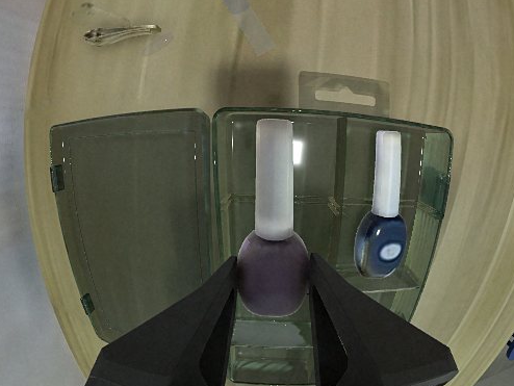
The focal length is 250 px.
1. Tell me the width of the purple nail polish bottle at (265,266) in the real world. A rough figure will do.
3 centimetres.
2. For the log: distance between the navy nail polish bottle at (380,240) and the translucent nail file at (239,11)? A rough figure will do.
16 centimetres.
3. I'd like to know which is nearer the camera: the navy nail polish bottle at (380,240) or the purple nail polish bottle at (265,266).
The purple nail polish bottle.
